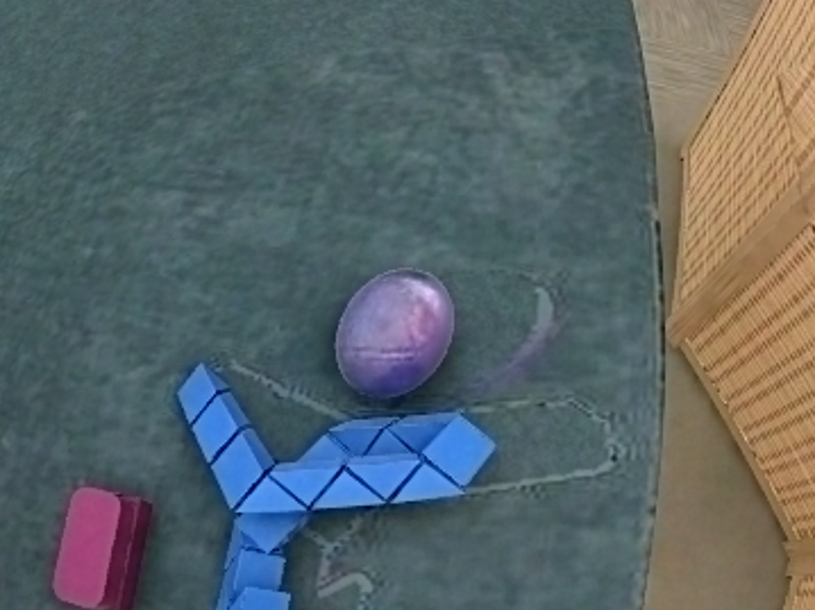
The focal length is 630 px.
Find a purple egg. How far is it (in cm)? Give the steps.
Pixel: (380, 325)
Opposite edges: (347, 380), (442, 285)
Apparent size = √((442 − 347)² + (380 − 285)²) = 134 px
Physical size ≈ 6.7 cm
Depth = focal length × physical size ÷ apparent size = 630 × 6.7 ÷ 134 = 31.5 cm
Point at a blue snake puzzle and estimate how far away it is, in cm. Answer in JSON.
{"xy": [284, 497], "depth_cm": 25.5}
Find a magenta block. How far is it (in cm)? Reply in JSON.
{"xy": [96, 536], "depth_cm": 27.2}
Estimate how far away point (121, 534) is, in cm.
27.9
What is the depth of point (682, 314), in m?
1.030
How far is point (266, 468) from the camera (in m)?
0.265
